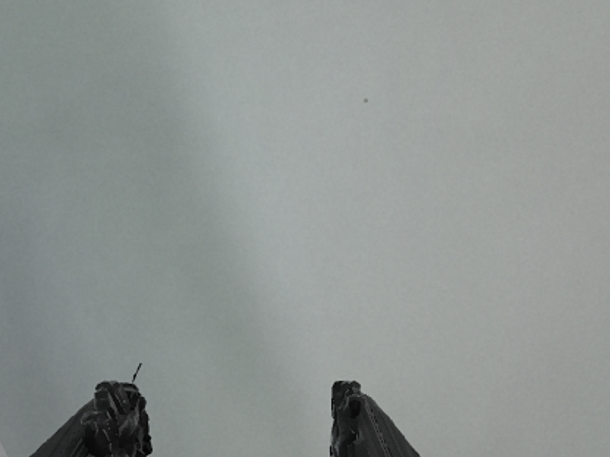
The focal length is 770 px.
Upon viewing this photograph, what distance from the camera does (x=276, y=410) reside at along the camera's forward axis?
15.20 inches

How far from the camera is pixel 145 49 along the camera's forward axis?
0.357 m

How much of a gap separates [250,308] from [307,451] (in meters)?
0.079

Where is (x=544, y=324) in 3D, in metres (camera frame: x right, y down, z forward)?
(0.113, 0.045, 0.369)

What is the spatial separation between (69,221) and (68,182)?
0.065 ft

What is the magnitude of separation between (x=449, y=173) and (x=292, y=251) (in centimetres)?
8.2

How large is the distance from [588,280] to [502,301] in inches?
1.58

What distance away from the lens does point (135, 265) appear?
37.7cm

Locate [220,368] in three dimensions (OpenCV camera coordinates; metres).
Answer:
(-0.042, 0.070, 0.384)

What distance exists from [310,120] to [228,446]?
0.554 feet

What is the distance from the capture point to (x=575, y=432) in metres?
0.377

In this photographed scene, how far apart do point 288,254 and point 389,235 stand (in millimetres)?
49

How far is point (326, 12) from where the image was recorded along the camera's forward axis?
349 millimetres

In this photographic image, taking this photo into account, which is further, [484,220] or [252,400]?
[252,400]

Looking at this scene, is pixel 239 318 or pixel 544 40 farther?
pixel 239 318

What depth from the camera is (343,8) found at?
0.348 metres

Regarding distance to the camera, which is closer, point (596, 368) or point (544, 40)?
point (544, 40)

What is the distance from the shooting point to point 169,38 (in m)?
0.356

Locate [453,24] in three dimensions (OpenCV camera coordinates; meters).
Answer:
(0.067, -0.092, 0.346)

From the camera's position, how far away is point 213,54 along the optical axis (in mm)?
356

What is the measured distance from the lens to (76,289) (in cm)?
38.2
